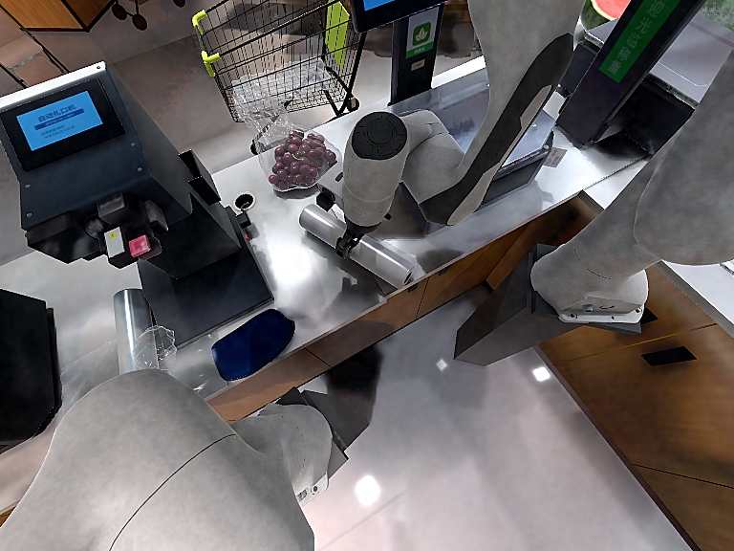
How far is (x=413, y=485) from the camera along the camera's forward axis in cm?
119.5

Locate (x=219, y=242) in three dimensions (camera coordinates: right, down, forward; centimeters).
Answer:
(-32.2, -7.2, 64.3)

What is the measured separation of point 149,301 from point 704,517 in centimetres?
174.0

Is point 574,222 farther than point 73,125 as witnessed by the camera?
Yes

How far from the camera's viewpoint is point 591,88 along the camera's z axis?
2.434 ft

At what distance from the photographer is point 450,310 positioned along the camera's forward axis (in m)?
1.480

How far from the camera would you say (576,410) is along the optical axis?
1.266 metres

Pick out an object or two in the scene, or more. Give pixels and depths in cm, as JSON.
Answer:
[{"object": "black boxy machine", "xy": [114, 194], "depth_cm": 37.4}, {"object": "black shopping cart", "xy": [294, 79], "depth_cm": 150.7}, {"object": "dark blue cloth", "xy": [268, 338], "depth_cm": 63.7}, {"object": "clear bag roll", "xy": [373, 245], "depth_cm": 66.7}]

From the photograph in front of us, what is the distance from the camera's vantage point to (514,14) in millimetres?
251

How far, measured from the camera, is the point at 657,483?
3.469 ft

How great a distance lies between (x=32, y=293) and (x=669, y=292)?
5.170ft

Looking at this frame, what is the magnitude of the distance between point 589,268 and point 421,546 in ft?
3.983

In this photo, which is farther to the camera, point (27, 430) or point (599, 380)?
point (599, 380)

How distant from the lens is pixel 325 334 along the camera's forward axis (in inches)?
26.37

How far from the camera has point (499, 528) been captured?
112.3 centimetres

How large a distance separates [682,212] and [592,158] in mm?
640

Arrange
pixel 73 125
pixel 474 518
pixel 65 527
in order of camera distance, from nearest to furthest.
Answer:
pixel 65 527, pixel 73 125, pixel 474 518

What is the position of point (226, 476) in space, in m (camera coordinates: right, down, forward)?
(-0.109, 0.157, 0.230)
